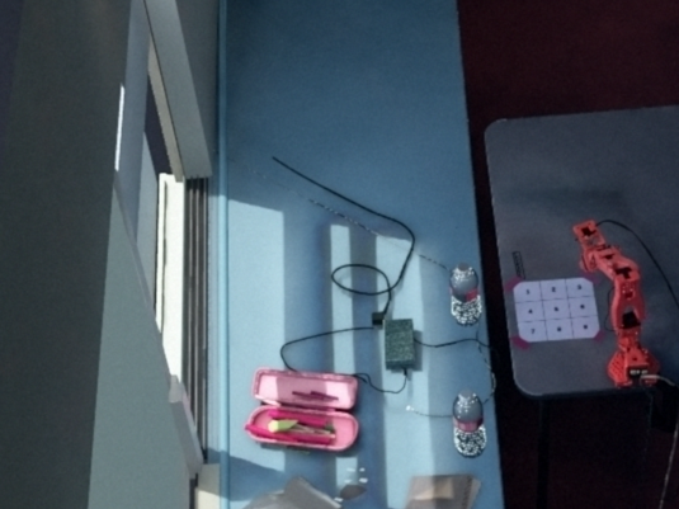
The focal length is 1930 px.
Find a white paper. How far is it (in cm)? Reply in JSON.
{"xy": [562, 298], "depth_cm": 441.7}
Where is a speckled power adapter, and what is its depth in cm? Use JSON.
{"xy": [399, 334], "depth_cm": 438.5}
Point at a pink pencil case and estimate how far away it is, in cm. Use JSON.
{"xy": [287, 389], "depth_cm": 432.1}
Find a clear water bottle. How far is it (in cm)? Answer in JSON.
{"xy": [467, 423], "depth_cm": 408.0}
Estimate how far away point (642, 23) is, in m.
6.058
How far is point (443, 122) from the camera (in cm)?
488.4
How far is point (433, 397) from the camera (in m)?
4.306
